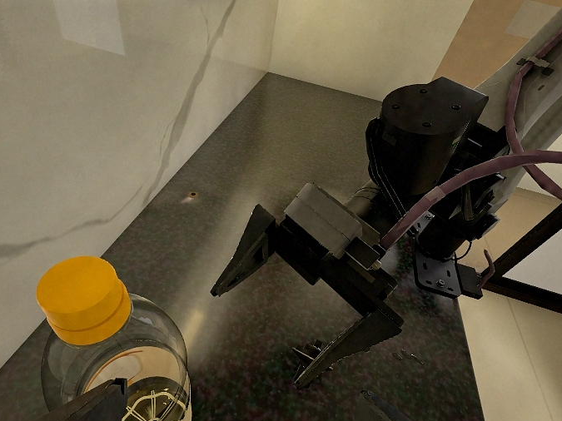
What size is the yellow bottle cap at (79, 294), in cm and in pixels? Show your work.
Real size ≈ 3.0 cm
Opposite edges: (63, 261), (95, 325)
Apparent size = √((95 − 63)² + (325 − 261)²) = 72 px
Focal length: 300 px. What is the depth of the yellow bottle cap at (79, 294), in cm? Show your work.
Depth = focal length × real size ÷ apparent size = 300 × 3.0 ÷ 72 = 12.5 cm
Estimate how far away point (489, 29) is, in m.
1.120
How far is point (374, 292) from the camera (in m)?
0.209
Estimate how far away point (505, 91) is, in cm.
25.9
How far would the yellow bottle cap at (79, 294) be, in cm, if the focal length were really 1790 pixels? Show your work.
Depth = focal length × real size ÷ apparent size = 1790 × 3.0 ÷ 72 = 74.6 cm
